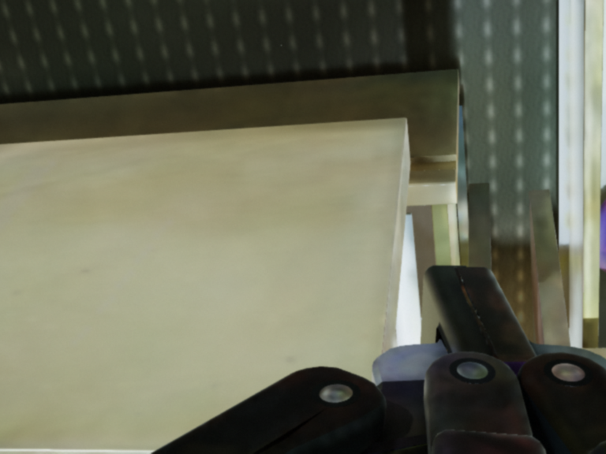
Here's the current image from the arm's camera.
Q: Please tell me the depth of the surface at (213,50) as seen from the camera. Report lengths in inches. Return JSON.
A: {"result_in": 36.1}
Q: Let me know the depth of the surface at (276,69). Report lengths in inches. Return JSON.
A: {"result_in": 36.2}
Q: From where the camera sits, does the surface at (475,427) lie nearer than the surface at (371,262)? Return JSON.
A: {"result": true}
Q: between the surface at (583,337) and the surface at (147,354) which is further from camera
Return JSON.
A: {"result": "surface at (583,337)"}
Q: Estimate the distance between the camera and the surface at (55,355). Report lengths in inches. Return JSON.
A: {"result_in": 9.7}
